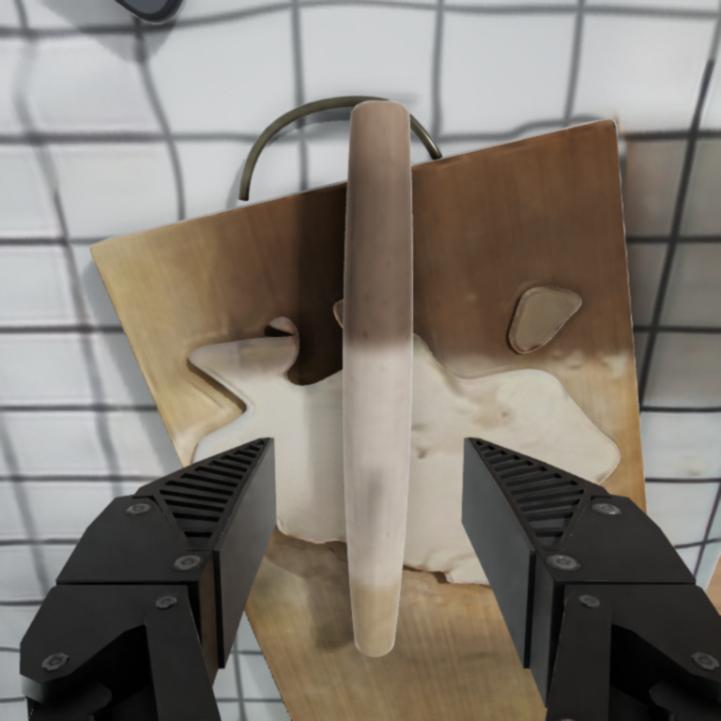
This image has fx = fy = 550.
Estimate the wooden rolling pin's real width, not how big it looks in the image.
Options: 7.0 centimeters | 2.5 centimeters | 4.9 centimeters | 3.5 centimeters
2.5 centimeters
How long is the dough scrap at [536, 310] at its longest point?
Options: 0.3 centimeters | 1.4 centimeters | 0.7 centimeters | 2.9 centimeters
2.9 centimeters
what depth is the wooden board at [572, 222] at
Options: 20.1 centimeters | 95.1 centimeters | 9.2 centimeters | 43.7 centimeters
20.1 centimeters
